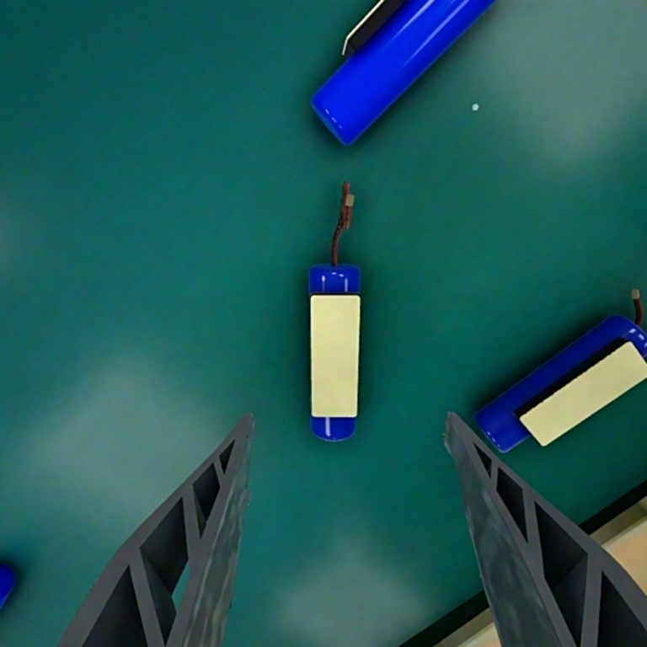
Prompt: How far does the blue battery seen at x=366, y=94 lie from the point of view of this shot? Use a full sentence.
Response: Seen from the camera, the blue battery seen at x=366, y=94 lies at a depth of 11.2 cm.

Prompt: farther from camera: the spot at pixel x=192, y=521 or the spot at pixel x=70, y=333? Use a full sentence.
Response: Between the spot at pixel x=192, y=521 and the spot at pixel x=70, y=333, the greater distance from the camera belongs to the spot at pixel x=70, y=333.

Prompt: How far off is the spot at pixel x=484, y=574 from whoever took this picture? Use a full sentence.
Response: From the viewpoint of this photo, the spot at pixel x=484, y=574 is 7.9 cm away.

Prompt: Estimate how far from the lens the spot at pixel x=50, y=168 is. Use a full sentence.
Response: Seen from the camera, the spot at pixel x=50, y=168 lies at a depth of 13.4 cm.

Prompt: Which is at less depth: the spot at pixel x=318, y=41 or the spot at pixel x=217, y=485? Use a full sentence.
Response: Of the spot at pixel x=318, y=41 and the spot at pixel x=217, y=485, nearest the camera position is the spot at pixel x=217, y=485.

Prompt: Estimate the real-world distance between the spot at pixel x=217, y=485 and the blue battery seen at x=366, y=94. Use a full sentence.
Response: From the spot at pixel x=217, y=485 to the blue battery seen at x=366, y=94 it is 11.0 cm.

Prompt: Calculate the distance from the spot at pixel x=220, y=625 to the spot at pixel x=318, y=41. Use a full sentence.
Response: The 3D distance between the spot at pixel x=220, y=625 and the spot at pixel x=318, y=41 comes to 15.3 cm.

